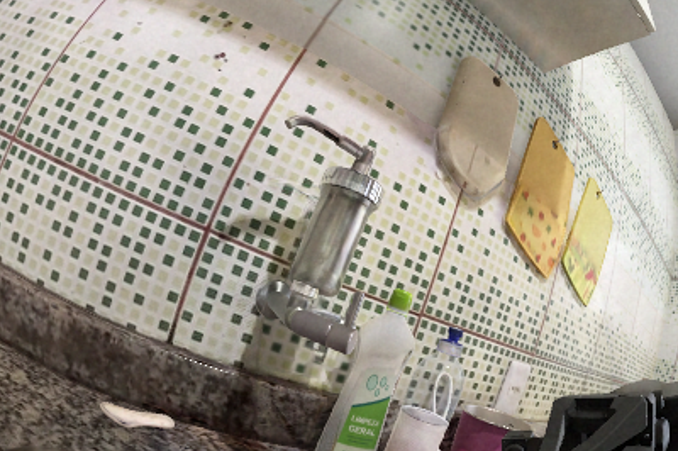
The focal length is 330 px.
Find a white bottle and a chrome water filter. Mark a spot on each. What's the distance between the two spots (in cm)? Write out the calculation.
White bottle: at (382, 348), depth ≈ 36.1 cm
Chrome water filter: at (329, 238), depth ≈ 31.9 cm
Offset across the image ≈ 13.0 cm
Depth offset = 36.1 − 31.9 = 4.2 cm
Distance = √(offset across the image² + depth offset²) = √(13.0² + 4.2²) = 13.7 cm
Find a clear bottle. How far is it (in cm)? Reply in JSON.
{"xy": [414, 423], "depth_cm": 31.7}
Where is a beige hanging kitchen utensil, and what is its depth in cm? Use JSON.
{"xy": [485, 114], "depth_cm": 51.3}
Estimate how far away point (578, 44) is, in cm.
51.1
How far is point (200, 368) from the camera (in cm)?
31.9
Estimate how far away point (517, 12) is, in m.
0.505
